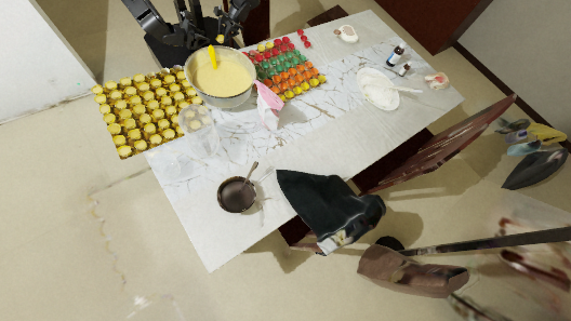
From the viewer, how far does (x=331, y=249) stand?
793 mm

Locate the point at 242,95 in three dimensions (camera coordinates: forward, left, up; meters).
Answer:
(0.982, 0.170, 0.263)

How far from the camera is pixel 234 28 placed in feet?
3.514

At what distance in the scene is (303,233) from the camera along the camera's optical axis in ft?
4.151

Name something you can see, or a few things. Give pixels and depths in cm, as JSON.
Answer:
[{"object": "clear pitcher", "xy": [190, 115], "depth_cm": 88.9}, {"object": "metal tray", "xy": [155, 123], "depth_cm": 100.7}, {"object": "white plate", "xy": [368, 70], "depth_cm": 129.5}, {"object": "black cloth", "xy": [324, 196], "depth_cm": 97.2}]

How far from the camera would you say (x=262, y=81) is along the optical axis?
117.1 centimetres

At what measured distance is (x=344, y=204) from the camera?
933mm

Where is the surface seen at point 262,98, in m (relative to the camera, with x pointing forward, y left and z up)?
(0.931, 0.087, 0.239)

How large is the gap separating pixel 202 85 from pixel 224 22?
0.333 metres

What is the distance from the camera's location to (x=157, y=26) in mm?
926

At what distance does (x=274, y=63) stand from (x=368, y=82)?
0.497 metres

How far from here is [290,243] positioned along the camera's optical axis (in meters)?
1.238

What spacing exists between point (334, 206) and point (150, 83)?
944mm

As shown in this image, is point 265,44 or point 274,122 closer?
point 274,122

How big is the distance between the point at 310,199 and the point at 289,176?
4.95 inches

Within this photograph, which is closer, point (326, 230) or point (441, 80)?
point (326, 230)

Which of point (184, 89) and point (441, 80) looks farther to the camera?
point (441, 80)

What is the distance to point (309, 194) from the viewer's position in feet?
3.136
